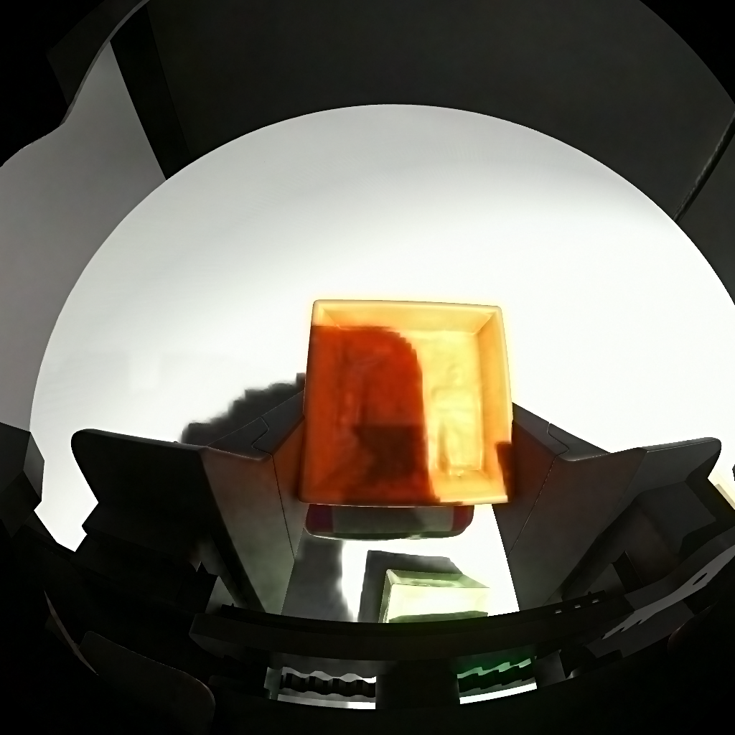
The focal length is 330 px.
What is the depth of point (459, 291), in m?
0.29
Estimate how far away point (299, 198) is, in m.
0.36
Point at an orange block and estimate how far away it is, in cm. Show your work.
Location: (365, 442)
Edge pixels: (303, 402), (512, 405)
Apparent size = sqrt((512 - 303)^2 + (405 - 402)^2) = 209 px
Physical size ≈ 5.3 cm
Depth = focal length * physical size / apparent size = 330 * 5.3 / 209 = 8.4 cm
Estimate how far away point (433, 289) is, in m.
0.29
